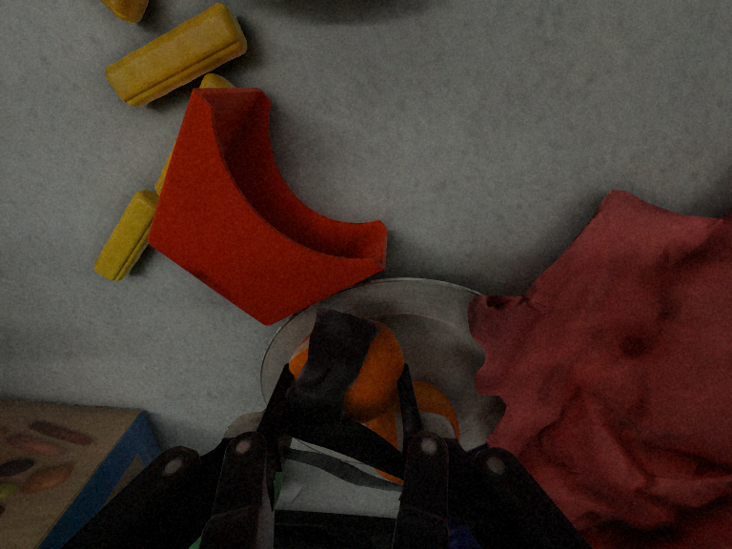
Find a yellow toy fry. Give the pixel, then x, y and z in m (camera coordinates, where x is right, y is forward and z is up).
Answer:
(126, 244), at (-0.108, 0.123, 0.014)

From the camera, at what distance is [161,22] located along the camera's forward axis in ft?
0.307

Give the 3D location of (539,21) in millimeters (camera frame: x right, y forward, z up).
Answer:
(59, 92, 86)

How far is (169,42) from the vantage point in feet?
0.288

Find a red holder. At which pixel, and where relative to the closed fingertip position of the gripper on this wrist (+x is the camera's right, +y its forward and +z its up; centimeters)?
[213,173], offset (-3.7, -5.0, 8.0)

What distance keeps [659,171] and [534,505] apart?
0.139 metres

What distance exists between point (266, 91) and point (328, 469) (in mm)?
146

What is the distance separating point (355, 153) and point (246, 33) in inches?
2.11

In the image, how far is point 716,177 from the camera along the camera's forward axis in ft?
0.383

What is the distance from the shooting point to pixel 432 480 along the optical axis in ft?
0.247

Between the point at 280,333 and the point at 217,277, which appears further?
the point at 280,333

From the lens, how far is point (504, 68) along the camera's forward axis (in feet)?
0.324

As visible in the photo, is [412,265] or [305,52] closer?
[305,52]

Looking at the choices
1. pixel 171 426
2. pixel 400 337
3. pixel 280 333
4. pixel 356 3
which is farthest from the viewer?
pixel 171 426

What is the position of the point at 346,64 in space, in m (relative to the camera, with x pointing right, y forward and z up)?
(-0.007, 0.099, 0.076)

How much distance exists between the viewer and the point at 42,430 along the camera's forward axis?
17.9 cm

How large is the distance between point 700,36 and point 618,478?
0.580 feet

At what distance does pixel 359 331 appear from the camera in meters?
0.111

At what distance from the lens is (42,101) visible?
0.105 meters
